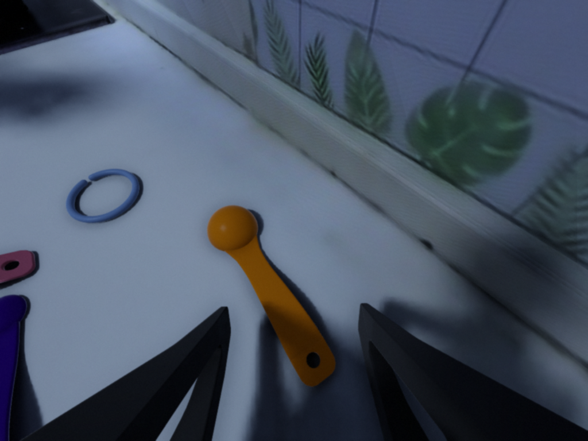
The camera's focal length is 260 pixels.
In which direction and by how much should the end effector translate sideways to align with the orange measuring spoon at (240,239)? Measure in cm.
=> left by 3.0 cm
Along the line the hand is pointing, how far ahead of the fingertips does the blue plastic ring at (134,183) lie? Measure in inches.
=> 3.5 in
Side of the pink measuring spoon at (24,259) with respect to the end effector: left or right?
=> left
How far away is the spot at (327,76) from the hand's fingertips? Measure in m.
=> 0.141 m
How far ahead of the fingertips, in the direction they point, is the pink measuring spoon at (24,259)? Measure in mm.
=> 44 mm
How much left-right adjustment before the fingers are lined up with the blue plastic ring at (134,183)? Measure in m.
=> left by 0.106 m
